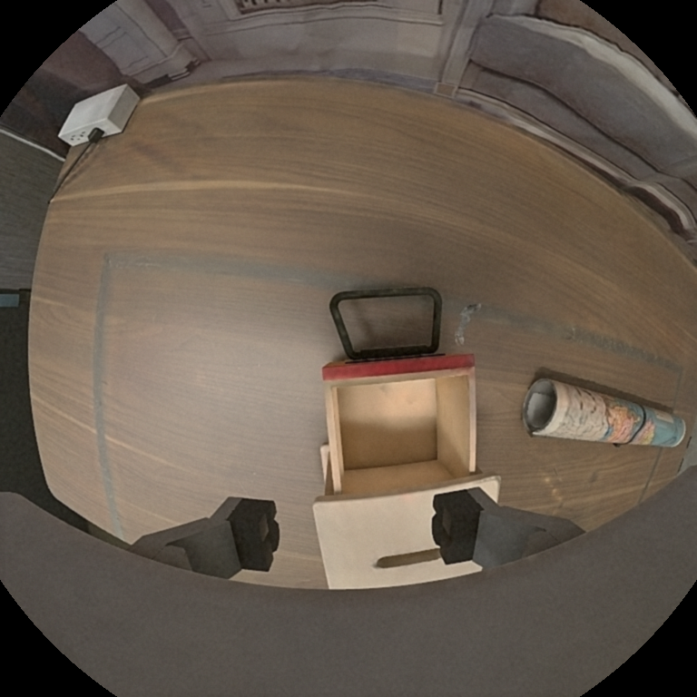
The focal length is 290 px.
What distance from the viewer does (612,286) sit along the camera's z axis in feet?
0.95

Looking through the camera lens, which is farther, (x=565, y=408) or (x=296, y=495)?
(x=296, y=495)

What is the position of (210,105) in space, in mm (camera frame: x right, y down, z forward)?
(-182, -320, 252)

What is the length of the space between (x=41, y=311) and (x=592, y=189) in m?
0.88

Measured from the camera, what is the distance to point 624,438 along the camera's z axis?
26.2 cm

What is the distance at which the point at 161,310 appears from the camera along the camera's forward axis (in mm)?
280

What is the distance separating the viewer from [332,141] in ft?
0.87

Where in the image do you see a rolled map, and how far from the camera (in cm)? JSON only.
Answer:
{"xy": [611, 417], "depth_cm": 24.6}

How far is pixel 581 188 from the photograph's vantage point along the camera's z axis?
0.900ft

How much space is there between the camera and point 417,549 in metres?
0.20

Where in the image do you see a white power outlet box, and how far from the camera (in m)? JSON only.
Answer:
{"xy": [112, 125], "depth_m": 0.222}

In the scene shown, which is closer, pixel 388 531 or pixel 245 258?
pixel 388 531

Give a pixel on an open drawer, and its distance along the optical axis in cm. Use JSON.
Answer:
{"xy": [433, 422], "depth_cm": 28.8}

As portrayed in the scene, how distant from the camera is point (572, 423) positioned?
0.804ft

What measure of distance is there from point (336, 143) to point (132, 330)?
324mm

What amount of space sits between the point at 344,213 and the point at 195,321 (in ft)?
0.64

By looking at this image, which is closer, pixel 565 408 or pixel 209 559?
pixel 209 559

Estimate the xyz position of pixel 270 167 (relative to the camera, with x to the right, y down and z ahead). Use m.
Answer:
(-0.086, -0.200, 0.267)

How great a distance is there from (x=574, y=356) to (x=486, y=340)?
0.14 metres

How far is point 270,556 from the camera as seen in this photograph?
66 millimetres
